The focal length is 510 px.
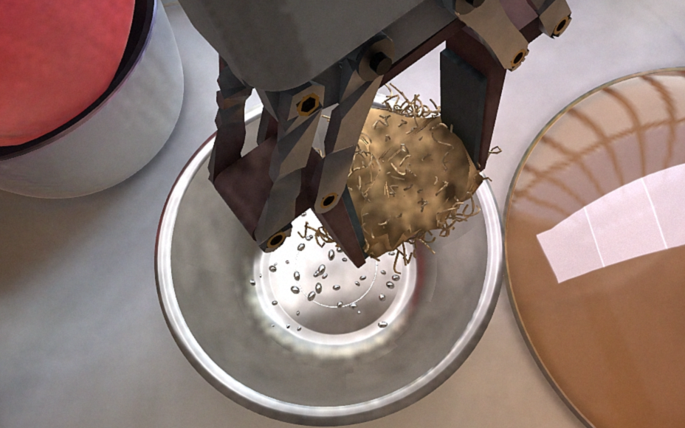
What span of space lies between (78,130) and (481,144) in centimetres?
24.8

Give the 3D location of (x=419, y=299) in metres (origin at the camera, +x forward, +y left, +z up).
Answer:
(0.357, -0.054, -0.060)

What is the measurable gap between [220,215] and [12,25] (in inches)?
6.40

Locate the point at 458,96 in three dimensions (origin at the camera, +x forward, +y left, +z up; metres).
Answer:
(0.182, -0.041, 0.042)

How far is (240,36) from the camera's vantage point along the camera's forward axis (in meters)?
0.087

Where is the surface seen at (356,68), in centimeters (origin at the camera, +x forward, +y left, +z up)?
(11.1, -0.3, 3.2)

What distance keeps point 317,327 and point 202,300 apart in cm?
8.3

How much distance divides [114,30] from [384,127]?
0.607 ft

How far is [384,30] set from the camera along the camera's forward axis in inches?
4.58

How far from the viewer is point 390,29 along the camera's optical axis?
11.7cm

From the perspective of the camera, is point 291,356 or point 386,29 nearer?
point 386,29

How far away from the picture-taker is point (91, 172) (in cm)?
36.0

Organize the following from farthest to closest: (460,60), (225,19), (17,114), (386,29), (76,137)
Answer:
(76,137)
(17,114)
(460,60)
(386,29)
(225,19)

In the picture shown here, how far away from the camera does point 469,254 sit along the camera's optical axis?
0.326 metres

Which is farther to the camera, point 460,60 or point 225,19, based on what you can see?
point 460,60

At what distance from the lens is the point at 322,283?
1.213 feet

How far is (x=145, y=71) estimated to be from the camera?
1.104 ft

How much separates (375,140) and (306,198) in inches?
2.68

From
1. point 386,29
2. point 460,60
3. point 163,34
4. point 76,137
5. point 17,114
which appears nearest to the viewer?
point 386,29

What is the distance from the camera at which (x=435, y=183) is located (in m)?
0.194

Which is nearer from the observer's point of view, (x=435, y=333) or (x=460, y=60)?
(x=460, y=60)

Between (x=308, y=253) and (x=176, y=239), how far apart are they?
100 millimetres

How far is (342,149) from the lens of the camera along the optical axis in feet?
0.434
